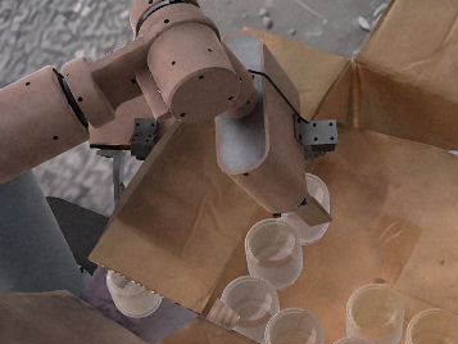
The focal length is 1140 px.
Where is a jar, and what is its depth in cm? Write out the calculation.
Pixel: (270, 250)
Edges: (246, 254), (302, 254)
Apparent size = 302 − 246 = 56 px
Real size ≈ 6.0 cm
Depth = focal length × real size ÷ apparent size = 1140 × 6.0 ÷ 56 = 122.1 cm
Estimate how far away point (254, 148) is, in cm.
102.4
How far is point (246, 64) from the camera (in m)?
1.063
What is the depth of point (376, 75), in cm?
130.0
